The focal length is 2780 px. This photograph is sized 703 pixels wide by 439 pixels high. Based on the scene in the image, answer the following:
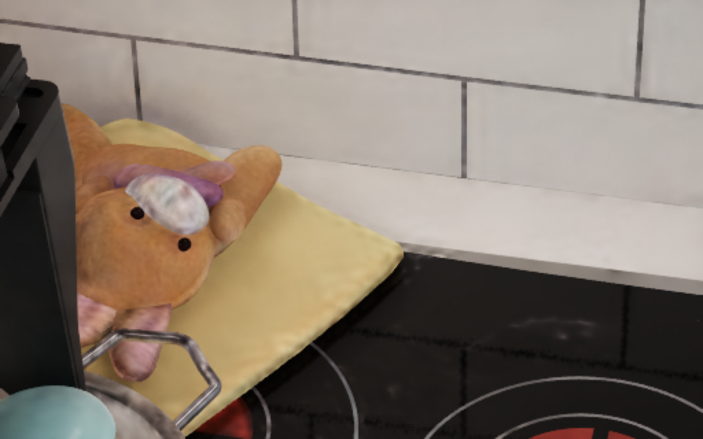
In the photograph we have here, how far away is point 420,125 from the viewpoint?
0.807m

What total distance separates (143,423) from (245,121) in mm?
157

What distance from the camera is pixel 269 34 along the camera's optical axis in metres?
0.800

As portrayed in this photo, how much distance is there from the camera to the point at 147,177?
2.454 ft

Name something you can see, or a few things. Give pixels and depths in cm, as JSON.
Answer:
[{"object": "silver metal pan", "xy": [133, 421], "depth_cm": 69.1}]

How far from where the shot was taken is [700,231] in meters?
0.793

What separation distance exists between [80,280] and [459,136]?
0.127 m

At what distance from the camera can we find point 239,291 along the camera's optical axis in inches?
29.86

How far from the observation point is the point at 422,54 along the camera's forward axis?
79.1 centimetres

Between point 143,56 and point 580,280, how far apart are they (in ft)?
0.483

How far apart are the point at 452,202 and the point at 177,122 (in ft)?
0.286

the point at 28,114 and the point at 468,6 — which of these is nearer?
the point at 28,114

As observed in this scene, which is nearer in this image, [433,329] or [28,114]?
[28,114]

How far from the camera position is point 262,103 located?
2.676 feet

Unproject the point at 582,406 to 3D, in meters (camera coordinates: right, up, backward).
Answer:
(0.061, -0.049, -0.729)

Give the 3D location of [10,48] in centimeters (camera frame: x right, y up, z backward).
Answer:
(-7.6, 3.8, -61.6)

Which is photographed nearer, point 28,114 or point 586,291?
point 28,114

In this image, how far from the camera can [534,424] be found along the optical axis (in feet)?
2.376
